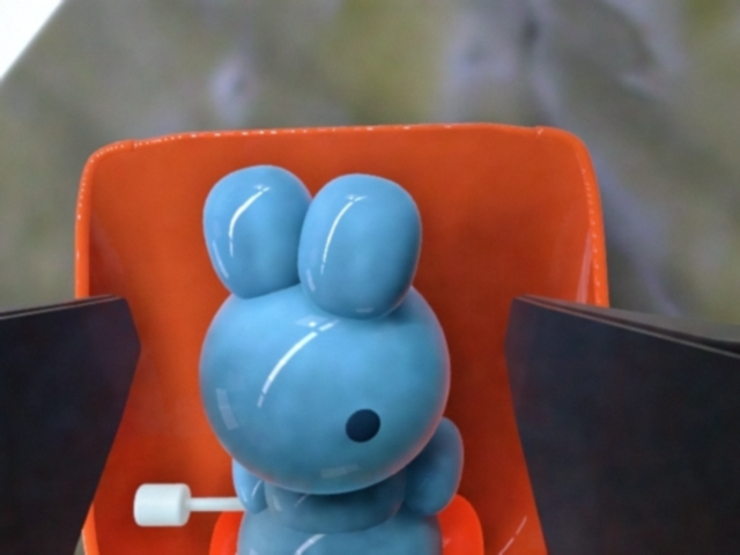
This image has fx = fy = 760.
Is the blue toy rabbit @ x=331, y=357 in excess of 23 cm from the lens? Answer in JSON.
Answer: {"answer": false}
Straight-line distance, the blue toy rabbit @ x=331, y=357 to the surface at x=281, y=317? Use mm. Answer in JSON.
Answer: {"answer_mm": 10}
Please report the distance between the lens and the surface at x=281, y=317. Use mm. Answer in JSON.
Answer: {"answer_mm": 109}
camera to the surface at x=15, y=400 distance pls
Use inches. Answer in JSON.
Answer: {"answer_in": 3}
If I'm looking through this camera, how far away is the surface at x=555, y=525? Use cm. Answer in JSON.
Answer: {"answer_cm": 9}
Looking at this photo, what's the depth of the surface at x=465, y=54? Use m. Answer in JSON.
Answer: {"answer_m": 0.17}
